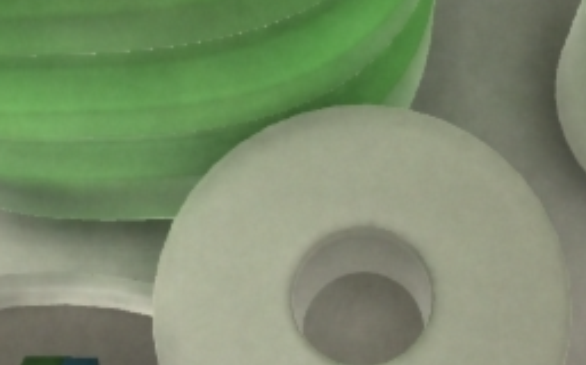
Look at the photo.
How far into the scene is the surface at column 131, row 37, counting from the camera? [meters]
0.135 meters
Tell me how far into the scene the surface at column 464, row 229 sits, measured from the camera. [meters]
0.155 meters
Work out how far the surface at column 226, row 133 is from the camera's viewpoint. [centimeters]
17.5 centimeters
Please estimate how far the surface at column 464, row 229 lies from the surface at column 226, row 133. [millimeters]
41 millimeters
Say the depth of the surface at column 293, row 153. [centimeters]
16.0 centimeters
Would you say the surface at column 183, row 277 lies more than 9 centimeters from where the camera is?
Yes
